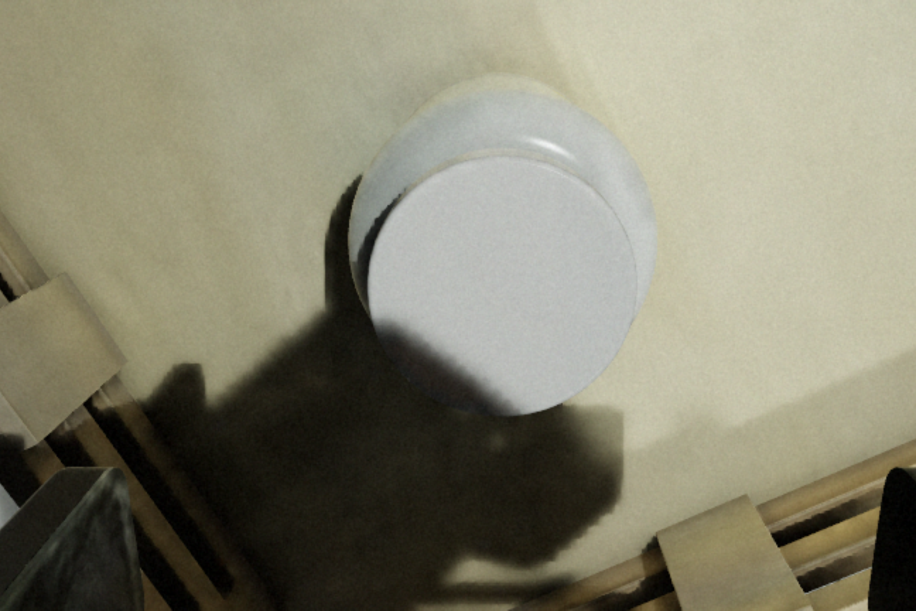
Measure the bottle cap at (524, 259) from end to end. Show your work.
True size ≈ 4.0 cm
Opposite edges: (406, 378), (596, 188)
Apparent size = √((596 - 406)² + (378 - 188)²) = 269 px
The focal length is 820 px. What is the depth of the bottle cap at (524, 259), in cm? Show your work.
Depth = focal length · true size / apparent size = 820 · 4.0 / 269 = 12.2 cm
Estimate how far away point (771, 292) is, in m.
0.227
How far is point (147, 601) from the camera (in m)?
0.204
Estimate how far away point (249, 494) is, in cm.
24.7
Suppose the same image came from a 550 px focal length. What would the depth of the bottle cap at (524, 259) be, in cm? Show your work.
Depth = focal length · true size / apparent size = 550 · 4.0 / 269 = 8.2 cm
